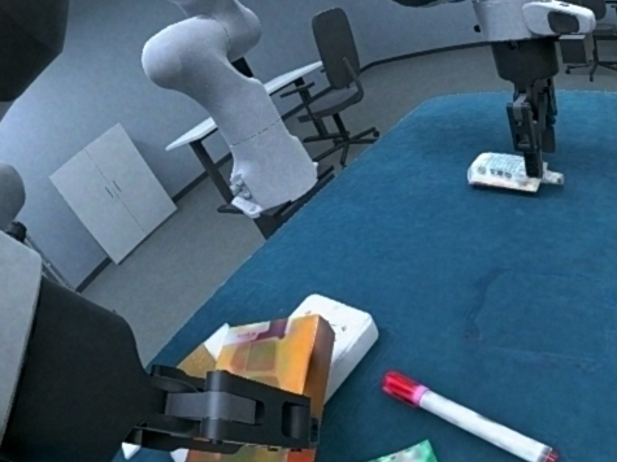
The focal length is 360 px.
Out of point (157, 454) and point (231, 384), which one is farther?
point (157, 454)

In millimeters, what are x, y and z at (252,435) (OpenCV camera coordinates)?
(-21, 72, 112)

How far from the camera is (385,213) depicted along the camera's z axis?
495 mm

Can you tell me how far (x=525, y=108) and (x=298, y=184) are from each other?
16.94 inches

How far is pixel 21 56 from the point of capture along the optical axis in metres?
0.104

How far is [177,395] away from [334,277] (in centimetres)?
31.8

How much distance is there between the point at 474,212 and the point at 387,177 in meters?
0.199

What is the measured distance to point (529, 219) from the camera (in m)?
0.355

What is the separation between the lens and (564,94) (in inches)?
23.37

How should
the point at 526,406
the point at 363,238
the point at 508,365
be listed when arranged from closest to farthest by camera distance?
the point at 526,406, the point at 508,365, the point at 363,238

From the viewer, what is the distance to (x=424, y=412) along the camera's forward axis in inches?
9.43

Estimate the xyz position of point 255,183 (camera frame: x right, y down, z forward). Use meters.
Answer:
(-0.098, -0.088, 0.654)

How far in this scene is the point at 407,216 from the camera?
46.6cm

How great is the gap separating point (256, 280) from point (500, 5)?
0.457 meters

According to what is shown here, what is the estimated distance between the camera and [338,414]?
272 millimetres

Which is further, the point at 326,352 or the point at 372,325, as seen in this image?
the point at 372,325

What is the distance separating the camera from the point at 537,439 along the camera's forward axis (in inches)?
7.01
